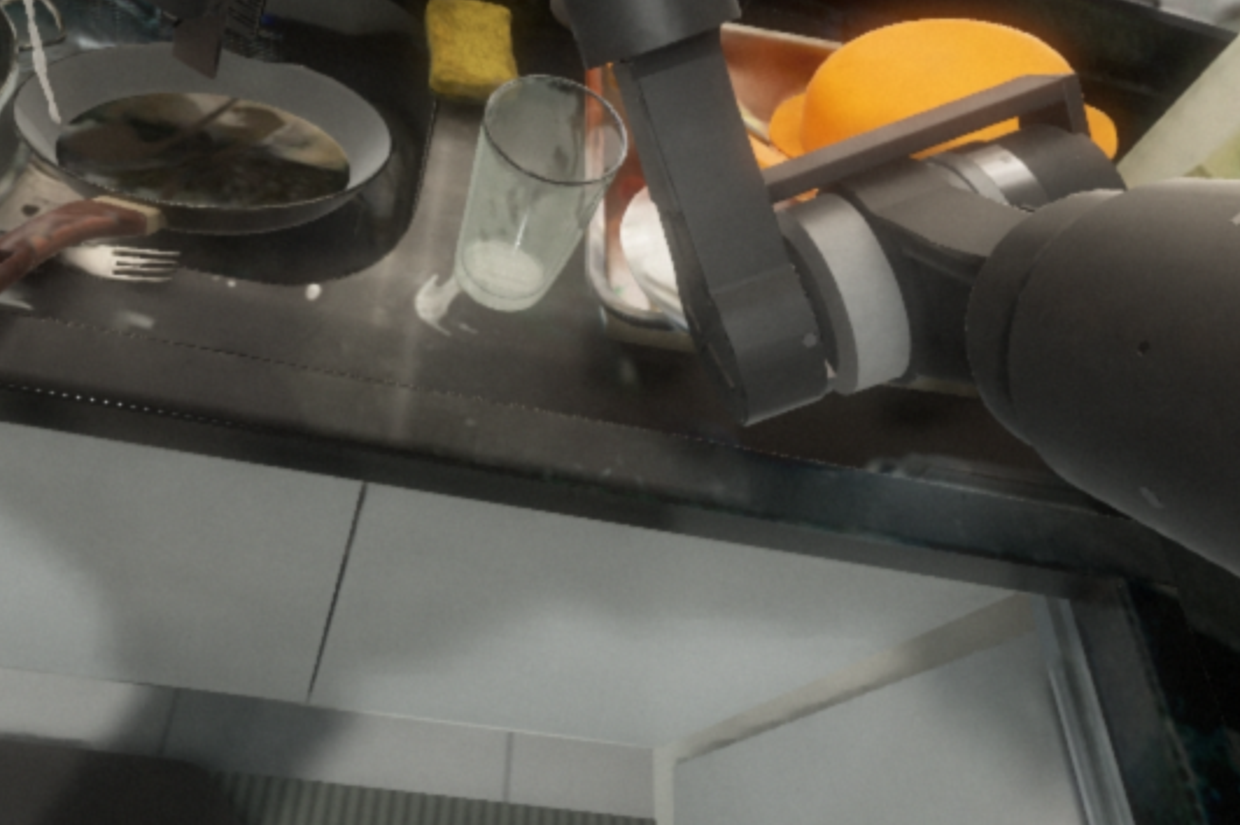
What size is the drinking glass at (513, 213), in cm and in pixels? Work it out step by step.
Actual span ≈ 14.2 cm
Opposite edges: (471, 298), (579, 84)
Apparent span = √((579 − 471)² + (298 − 84)²) = 240 px
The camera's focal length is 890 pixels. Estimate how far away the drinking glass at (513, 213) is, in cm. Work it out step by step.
Depth = focal length × actual span / apparent span = 890 × 14.2 / 240 = 52.7 cm
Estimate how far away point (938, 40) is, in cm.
59.9
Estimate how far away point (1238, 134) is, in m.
0.655
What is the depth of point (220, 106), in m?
0.769
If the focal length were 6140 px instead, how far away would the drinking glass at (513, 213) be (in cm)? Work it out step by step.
Depth = focal length × actual span / apparent span = 6140 × 14.2 / 240 = 363.3 cm
